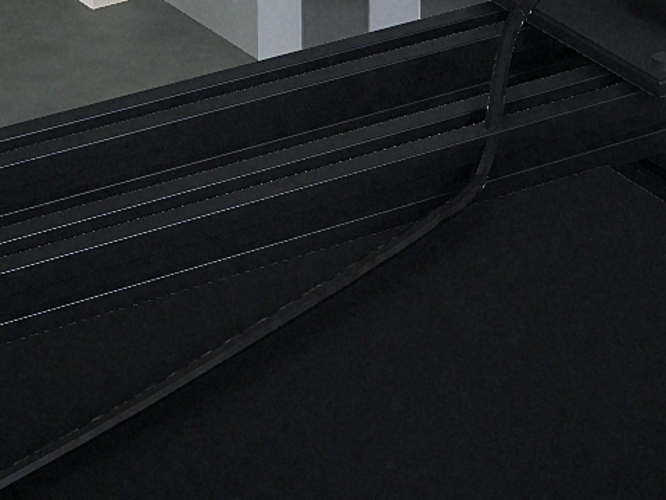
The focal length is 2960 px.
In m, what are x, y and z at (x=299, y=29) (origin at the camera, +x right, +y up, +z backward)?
(-0.018, 0.119, -1.595)

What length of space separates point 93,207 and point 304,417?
0.423 feet

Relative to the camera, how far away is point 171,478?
932mm

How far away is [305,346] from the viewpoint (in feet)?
3.297

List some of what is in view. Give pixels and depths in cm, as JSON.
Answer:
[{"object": "black cable", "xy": [457, 203], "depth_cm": 107.2}]

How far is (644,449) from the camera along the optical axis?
94.8 cm

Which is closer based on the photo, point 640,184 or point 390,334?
point 390,334

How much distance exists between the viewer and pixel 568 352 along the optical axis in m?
1.002

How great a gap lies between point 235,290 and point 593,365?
13.2 centimetres

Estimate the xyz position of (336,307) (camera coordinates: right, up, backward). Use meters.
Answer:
(0.001, -0.020, -1.029)

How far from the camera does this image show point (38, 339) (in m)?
1.009

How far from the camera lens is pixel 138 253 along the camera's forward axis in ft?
3.376

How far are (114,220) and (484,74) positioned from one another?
208 mm

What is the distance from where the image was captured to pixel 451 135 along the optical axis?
43.10 inches

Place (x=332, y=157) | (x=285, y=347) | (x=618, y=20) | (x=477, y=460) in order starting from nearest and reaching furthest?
(x=477, y=460)
(x=285, y=347)
(x=332, y=157)
(x=618, y=20)

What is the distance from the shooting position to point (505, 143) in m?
1.102

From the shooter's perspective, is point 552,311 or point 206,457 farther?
point 552,311

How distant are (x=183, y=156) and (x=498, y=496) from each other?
25.2 centimetres
